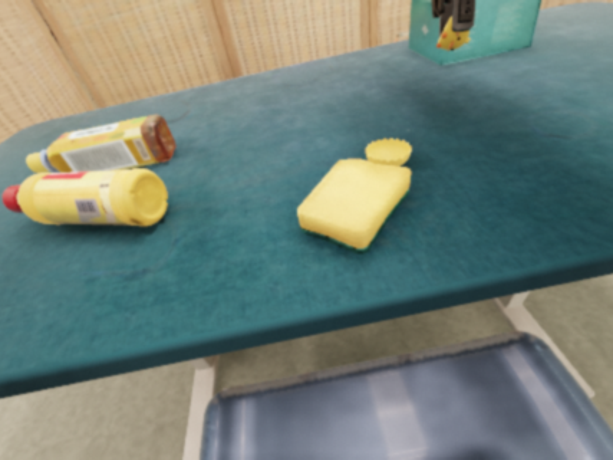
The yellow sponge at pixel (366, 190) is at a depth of 26.0 centimetres.
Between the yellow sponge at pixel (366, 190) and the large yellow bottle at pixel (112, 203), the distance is 24.4 centimetres.
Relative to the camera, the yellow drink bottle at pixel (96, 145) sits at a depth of 39.3 centimetres.
